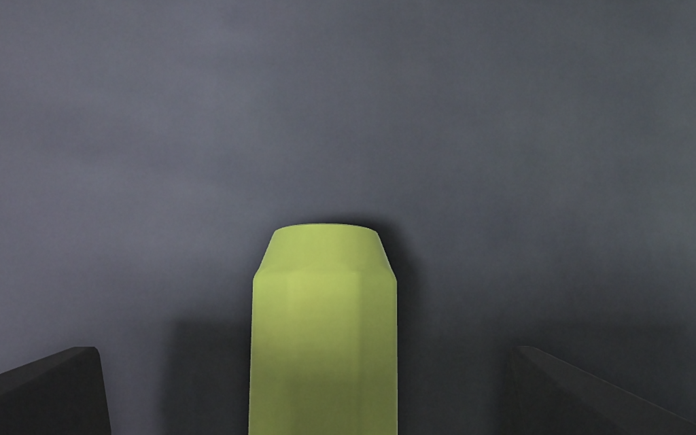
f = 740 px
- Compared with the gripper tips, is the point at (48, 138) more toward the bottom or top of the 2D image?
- top
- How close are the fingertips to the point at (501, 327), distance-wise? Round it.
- around 3 cm
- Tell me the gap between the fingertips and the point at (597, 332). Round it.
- around 4 cm
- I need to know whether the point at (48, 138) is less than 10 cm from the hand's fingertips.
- yes
